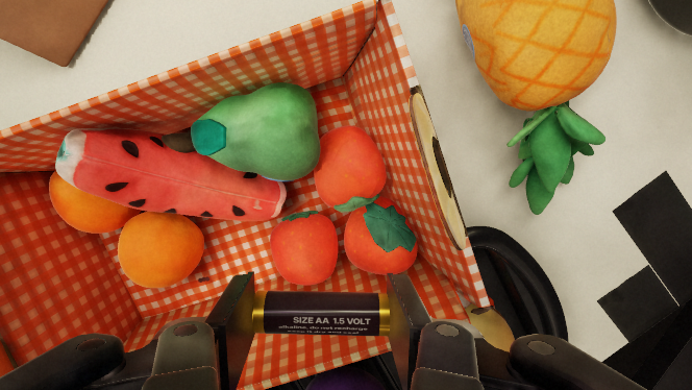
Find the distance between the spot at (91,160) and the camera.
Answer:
198mm
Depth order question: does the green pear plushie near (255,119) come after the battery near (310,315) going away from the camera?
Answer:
yes
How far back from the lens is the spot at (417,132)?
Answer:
166mm
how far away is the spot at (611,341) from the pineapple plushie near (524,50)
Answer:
271mm
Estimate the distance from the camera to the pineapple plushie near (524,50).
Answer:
217mm
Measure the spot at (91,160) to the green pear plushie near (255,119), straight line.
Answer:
87mm
